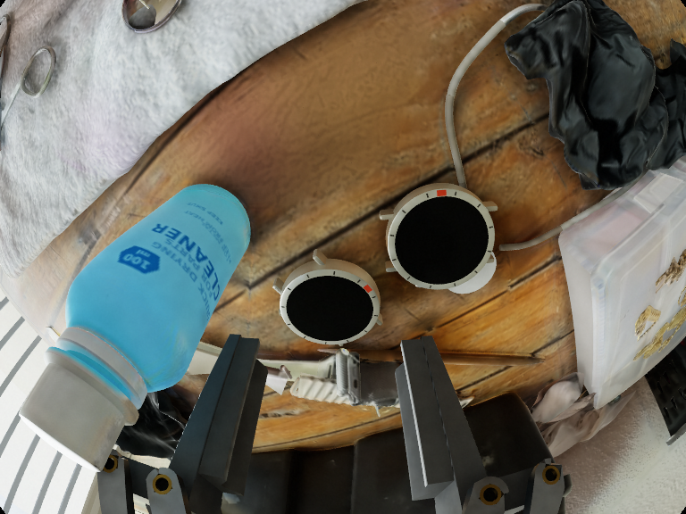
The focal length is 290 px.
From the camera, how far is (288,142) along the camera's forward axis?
0.104 metres

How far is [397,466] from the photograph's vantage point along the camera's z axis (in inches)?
7.24

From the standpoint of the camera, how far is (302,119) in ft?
0.328

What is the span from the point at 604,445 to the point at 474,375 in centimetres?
26.1

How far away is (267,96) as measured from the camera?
95 mm

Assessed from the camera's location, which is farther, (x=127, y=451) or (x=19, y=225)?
(x=127, y=451)

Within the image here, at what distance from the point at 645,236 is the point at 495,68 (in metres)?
0.096

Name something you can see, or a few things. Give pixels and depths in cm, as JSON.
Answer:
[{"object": "blue bottle", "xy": [161, 297], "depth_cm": 5.8}, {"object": "black glove", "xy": [598, 51], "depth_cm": 5.8}, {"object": "ribbed white watch strap", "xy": [318, 392], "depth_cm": 17.0}]

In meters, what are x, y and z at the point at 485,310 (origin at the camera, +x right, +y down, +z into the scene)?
(0.080, 0.030, 0.148)

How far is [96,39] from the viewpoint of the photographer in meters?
0.062

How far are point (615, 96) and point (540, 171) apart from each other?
0.051 meters

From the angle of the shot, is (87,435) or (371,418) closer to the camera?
(87,435)

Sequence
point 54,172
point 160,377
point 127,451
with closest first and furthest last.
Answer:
point 160,377, point 54,172, point 127,451

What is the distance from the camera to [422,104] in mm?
96

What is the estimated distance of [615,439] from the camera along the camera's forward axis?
18.8cm

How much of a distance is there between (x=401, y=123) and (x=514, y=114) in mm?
49

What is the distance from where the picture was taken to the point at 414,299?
0.143m

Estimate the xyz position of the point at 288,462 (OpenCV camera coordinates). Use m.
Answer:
(-0.051, 0.196, 0.228)
